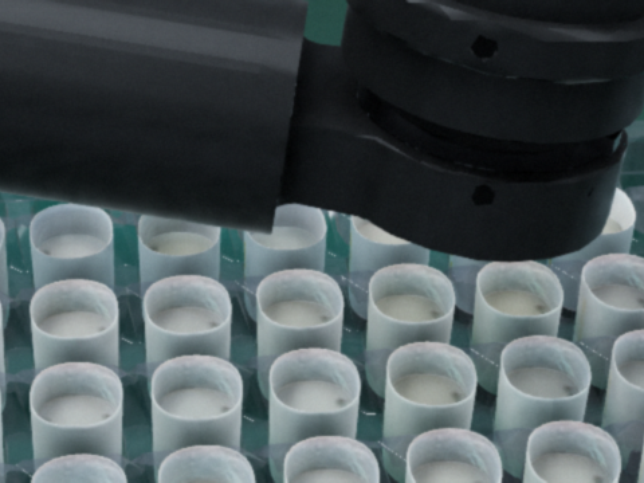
Tell me the distance between the camera and the white container at (73,400).
[A] 59.4 centimetres [B] 109.3 centimetres [C] 201.1 centimetres [D] 32.3 centimetres
-> [A]
Where along the depth axis is the spot at (311,66), counting from the camera?
[A] 80.5 centimetres [B] 38.2 centimetres
-> [B]
Quick one: depth of the spot at (90,85)?
[A] 51.8 centimetres [B] 35.7 centimetres
-> [B]
Checking: how far is the spot at (163,482) from my camera right now?
[A] 55.8 centimetres [B] 94.8 centimetres
-> [A]
Can you tell me whether the spot at (227,156) or the spot at (145,250) is closer to the camera?
[A] the spot at (227,156) [B] the spot at (145,250)
-> [A]
Guess how far the spot at (334,439) is from the lens.
[A] 122.4 centimetres [B] 56.7 centimetres [C] 26.3 centimetres [D] 12.2 centimetres
-> [B]
